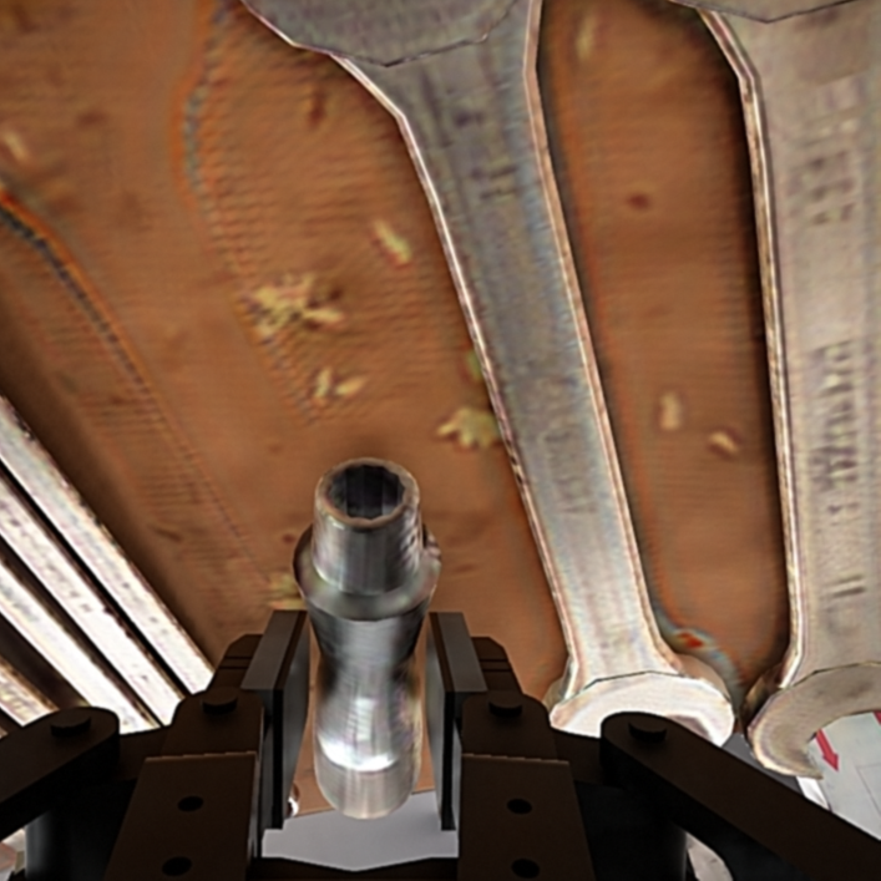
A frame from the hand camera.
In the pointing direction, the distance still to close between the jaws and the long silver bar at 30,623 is 2.4 cm.
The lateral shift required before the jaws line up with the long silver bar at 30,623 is 7.4 cm to the left.
